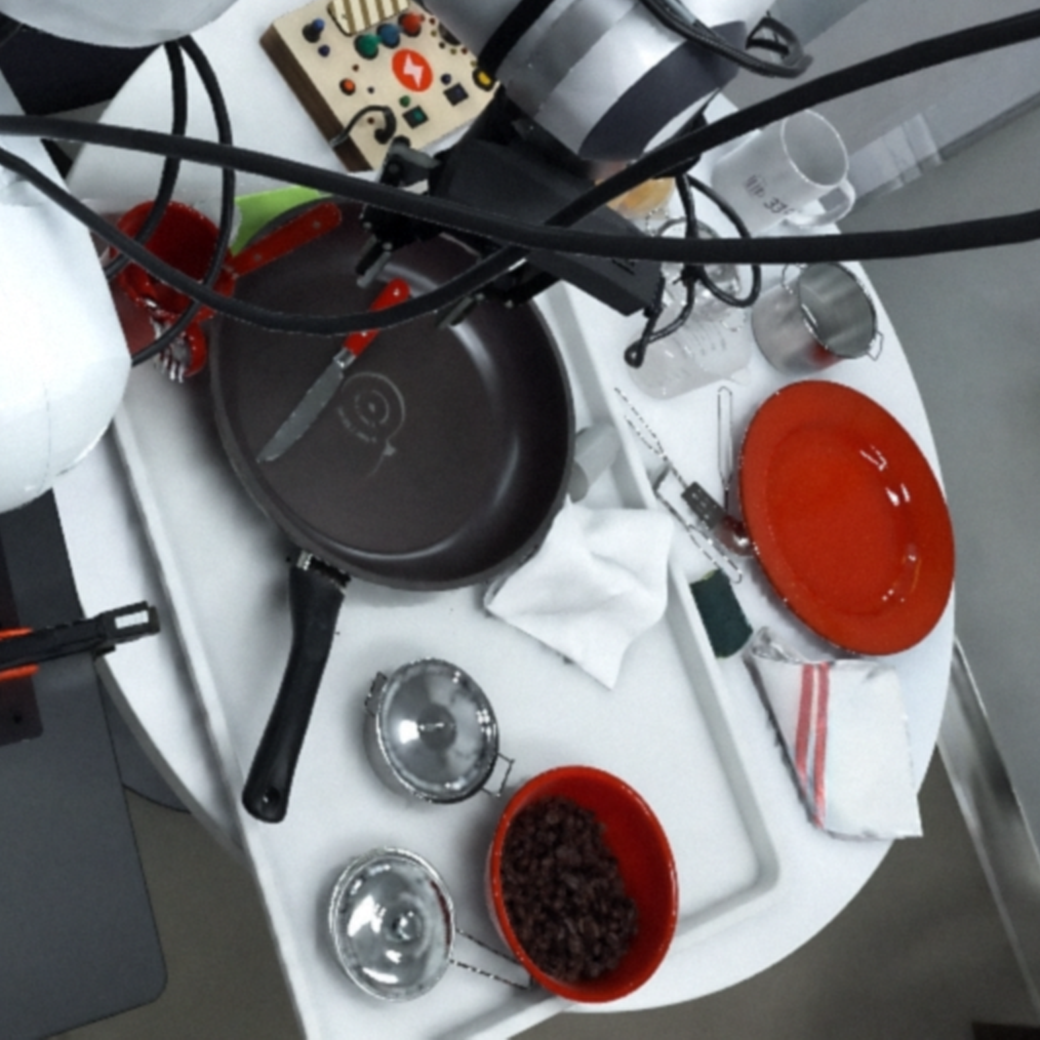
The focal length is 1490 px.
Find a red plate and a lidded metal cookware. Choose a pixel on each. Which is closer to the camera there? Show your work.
Red plate: at (841, 523), depth ≈ 135.6 cm
Lidded metal cookware: at (373, 906), depth ≈ 98.8 cm
Depths: 98.8 < 135.6
Closer: lidded metal cookware
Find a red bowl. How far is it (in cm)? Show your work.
Position in the image: (656, 894)
Opposite edges: (530, 780), (635, 990)
Span in the image = √((635 − 530)² + (990 − 780)²) = 235 px
Actual span ≈ 16.2 cm
Depth = focal length × actual span ÷ span in the image = 1490 × 16.2 ÷ 235 = 102.7 cm
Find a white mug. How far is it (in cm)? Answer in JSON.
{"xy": [799, 153], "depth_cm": 141.2}
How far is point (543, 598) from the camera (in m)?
1.140
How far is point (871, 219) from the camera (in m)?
2.334
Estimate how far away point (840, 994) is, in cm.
213.5
